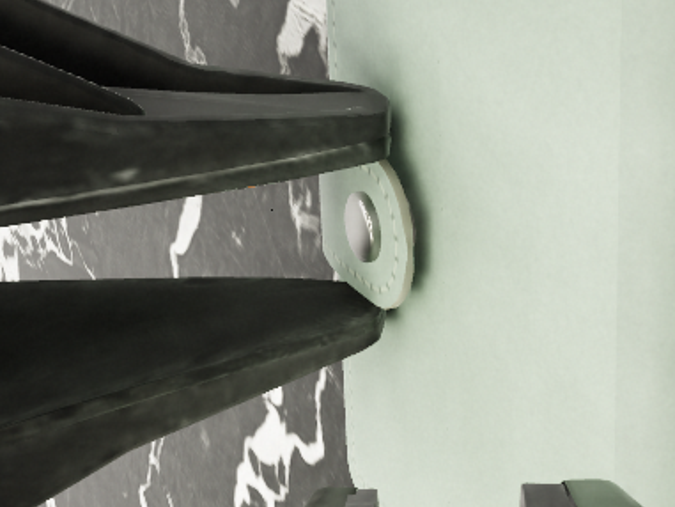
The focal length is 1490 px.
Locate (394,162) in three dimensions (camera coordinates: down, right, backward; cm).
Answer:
(-1.2, 0.8, -20.0)

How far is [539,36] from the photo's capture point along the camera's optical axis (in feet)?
0.544

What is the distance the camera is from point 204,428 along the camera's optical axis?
326mm

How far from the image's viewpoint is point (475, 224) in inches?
7.25

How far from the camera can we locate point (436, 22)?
182 mm

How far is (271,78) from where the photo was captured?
0.202m

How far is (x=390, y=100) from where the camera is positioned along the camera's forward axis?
197 mm

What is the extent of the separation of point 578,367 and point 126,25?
168 millimetres

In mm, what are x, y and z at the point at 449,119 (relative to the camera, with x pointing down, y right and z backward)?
(-17, 14, -184)

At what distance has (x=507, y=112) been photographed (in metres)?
0.173

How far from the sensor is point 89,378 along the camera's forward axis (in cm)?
19.0

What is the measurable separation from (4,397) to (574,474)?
0.071 metres

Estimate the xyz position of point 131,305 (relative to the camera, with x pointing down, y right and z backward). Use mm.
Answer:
(7, -29, -212)

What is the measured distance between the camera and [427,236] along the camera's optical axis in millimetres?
195
